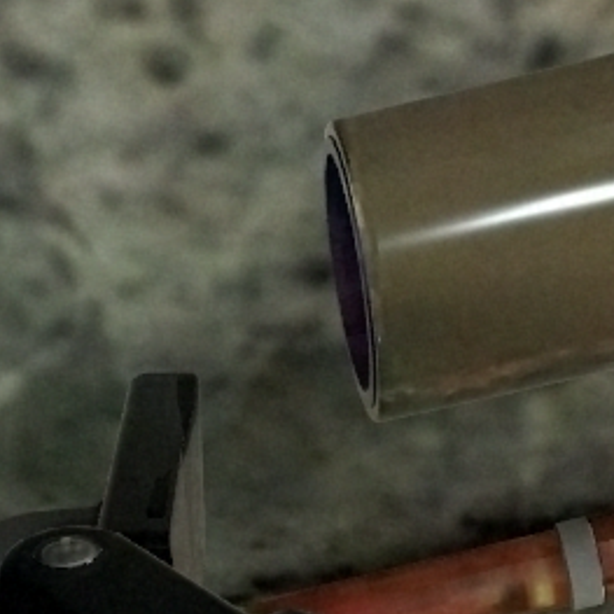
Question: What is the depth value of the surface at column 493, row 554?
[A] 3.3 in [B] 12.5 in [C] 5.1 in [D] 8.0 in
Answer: B

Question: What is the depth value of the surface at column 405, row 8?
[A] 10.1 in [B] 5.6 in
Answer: A

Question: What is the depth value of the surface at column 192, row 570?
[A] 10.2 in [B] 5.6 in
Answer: B

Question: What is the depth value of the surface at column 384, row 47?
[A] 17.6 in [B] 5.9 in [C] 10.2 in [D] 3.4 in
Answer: C

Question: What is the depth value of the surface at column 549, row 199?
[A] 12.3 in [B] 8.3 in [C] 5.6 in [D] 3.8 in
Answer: B

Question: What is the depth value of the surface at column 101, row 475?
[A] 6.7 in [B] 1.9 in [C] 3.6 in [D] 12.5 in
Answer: D

